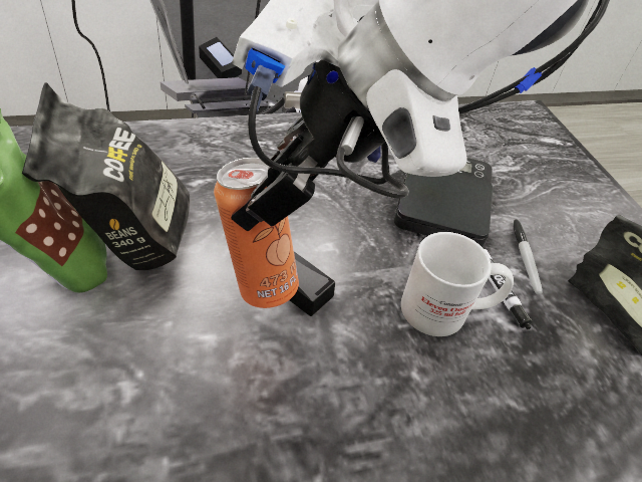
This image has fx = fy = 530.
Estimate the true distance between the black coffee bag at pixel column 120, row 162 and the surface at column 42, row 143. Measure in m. 0.078
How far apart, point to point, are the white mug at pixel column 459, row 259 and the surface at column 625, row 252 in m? 0.194
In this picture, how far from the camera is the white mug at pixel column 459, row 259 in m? 0.632
